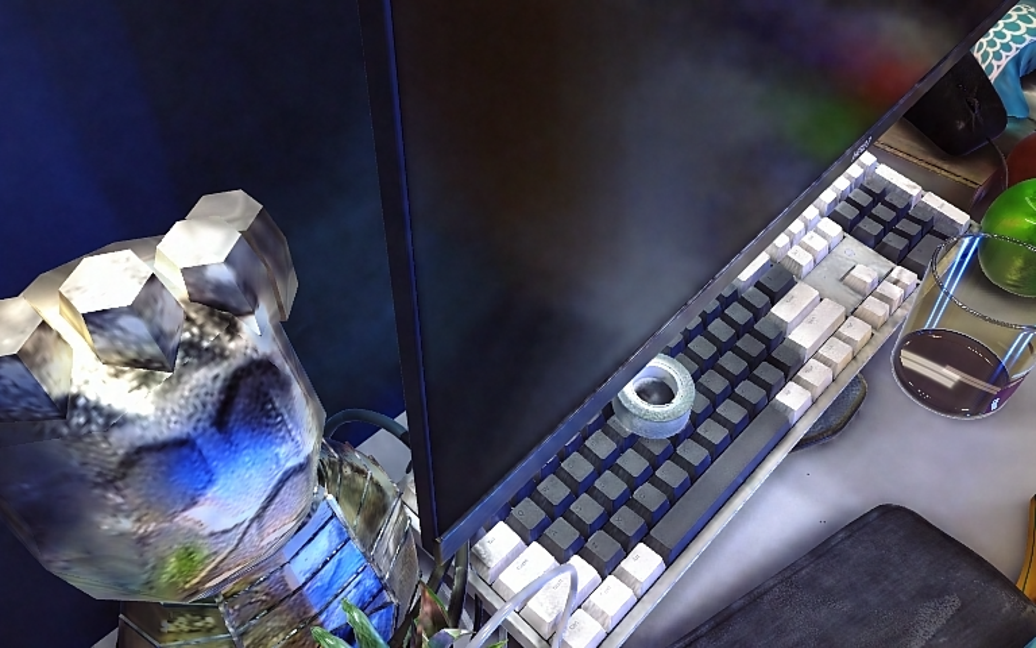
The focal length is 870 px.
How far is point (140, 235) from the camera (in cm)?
33.7
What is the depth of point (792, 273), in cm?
57.2
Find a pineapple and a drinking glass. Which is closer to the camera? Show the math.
Pineapple: pixel (436, 617), depth ≈ 23.6 cm
Drinking glass: pixel (948, 332), depth ≈ 50.4 cm
Comparison: 23.6 < 50.4
Answer: pineapple
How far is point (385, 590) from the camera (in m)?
0.38
